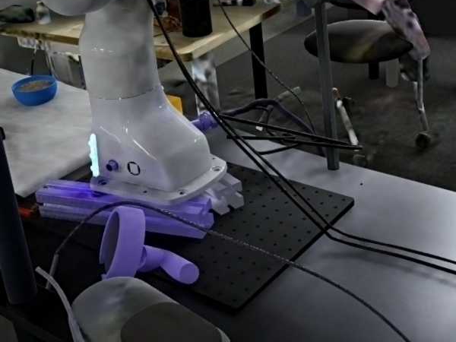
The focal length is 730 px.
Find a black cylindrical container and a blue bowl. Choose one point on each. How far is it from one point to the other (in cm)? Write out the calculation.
Black cylindrical container: pixel (195, 20), depth ≈ 179.2 cm
Blue bowl: pixel (34, 96), depth ≈ 163.6 cm
Gap across the image ≈ 39.2 cm
Depth gap = 179.2 - 163.6 = 15.6 cm
Total distance = √(gap across the image² + depth gap²) = √(39.2² + 15.6²) = 42.2 cm
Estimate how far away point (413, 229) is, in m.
1.09
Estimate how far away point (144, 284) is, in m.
0.89
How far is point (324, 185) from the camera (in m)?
1.22
